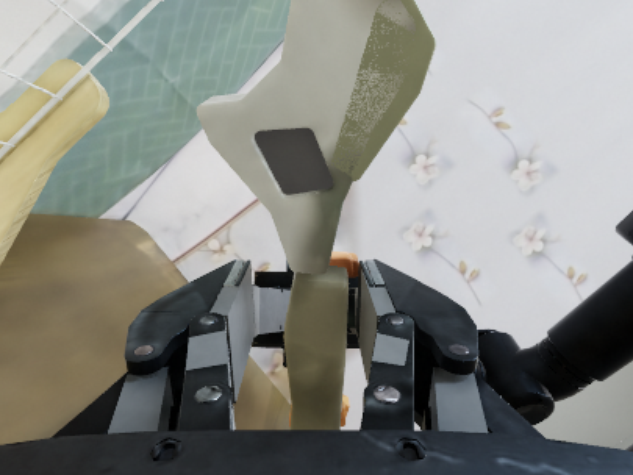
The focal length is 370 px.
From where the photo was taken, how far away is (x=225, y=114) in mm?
91

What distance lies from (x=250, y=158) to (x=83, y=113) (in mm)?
231

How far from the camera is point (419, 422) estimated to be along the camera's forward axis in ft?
0.288

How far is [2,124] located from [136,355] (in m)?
0.288

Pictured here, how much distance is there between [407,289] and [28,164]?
0.292 meters

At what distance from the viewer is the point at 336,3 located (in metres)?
0.081

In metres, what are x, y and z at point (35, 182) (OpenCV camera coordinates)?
(-0.203, -0.039, 0.267)

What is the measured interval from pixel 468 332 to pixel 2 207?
1.066 ft

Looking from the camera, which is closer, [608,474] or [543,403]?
[608,474]

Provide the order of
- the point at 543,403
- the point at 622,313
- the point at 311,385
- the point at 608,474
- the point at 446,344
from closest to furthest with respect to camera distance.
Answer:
the point at 608,474 → the point at 446,344 → the point at 311,385 → the point at 622,313 → the point at 543,403

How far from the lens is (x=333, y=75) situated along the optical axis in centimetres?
8.7

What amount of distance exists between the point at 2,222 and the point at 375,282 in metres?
0.297

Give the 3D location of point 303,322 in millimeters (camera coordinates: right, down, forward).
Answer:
(-4, 29, 124)

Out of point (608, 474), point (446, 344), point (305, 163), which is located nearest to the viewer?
point (608, 474)

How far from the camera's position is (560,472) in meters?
0.033

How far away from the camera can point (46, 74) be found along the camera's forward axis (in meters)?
0.263

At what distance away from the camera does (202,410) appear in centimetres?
5.8

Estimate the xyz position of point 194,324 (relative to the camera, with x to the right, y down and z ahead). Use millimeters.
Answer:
(-28, 20, 84)

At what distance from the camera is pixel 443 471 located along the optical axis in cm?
3.4

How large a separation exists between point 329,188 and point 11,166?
279 millimetres

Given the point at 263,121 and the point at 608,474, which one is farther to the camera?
the point at 263,121

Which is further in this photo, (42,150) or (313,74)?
(42,150)

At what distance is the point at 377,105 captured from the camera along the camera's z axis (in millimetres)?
91
